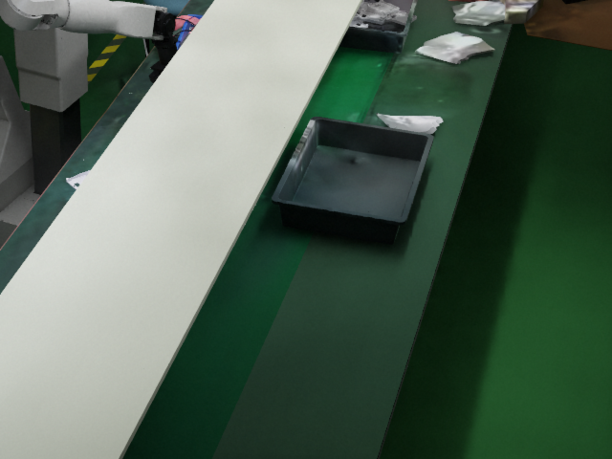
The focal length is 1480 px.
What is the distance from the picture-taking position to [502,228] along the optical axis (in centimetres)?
526.0

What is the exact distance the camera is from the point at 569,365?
4.624 meters

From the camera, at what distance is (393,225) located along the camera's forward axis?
12.322ft

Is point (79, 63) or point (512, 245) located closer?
point (79, 63)

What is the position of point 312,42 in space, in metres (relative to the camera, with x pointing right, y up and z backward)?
(0.016, 0.476, -3.764)

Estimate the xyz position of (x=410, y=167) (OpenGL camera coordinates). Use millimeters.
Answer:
(292, 172, -4124)

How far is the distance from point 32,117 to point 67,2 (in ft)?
2.685

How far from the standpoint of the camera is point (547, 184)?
5526 millimetres

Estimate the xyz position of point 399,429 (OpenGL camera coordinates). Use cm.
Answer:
(27.3, -58.7, -433.2)

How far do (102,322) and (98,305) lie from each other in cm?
5.5

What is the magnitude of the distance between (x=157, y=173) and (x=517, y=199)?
248.2 centimetres

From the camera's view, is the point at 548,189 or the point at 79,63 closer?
the point at 79,63

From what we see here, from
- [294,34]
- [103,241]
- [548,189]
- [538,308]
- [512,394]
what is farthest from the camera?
[548,189]

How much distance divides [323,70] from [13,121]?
4.880 ft

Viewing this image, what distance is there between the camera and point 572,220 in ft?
17.471

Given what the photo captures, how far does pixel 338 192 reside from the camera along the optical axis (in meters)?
3.991

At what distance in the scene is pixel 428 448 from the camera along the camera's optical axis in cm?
427.3

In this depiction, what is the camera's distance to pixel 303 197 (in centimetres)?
396.1

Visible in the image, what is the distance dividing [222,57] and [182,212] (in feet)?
2.334

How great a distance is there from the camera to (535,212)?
5.356 m

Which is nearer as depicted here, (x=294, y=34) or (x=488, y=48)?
(x=294, y=34)

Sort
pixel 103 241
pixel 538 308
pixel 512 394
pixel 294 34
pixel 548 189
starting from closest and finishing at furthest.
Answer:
pixel 103 241
pixel 294 34
pixel 512 394
pixel 538 308
pixel 548 189

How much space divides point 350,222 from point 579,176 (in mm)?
2028
